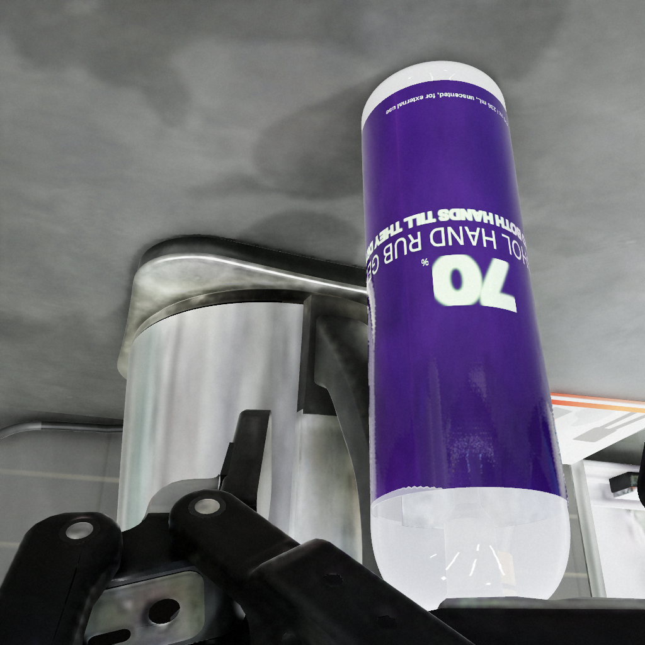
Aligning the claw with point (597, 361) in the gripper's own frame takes 0.14 m right and 0.07 m down.
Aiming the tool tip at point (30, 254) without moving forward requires 0.16 m left and 0.01 m up.
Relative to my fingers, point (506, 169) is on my right.
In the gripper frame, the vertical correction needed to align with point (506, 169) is 0.06 m up.
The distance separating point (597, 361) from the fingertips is 0.28 m.
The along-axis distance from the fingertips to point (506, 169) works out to 0.05 m.
